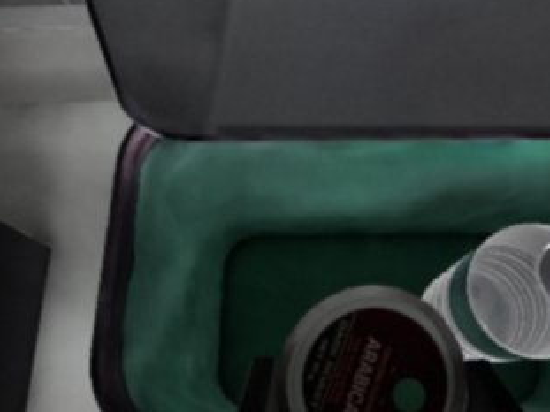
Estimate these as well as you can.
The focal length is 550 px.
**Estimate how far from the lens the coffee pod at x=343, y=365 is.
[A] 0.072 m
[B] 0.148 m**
B

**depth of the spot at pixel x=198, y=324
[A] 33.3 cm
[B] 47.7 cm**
A

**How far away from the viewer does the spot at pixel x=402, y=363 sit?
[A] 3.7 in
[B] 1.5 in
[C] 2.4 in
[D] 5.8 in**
D

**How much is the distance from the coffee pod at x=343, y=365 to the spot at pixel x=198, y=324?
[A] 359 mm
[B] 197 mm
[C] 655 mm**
B

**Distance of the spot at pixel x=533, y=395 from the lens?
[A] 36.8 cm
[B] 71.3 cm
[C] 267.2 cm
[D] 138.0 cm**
A

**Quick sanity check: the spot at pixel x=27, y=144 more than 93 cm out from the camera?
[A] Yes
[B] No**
B

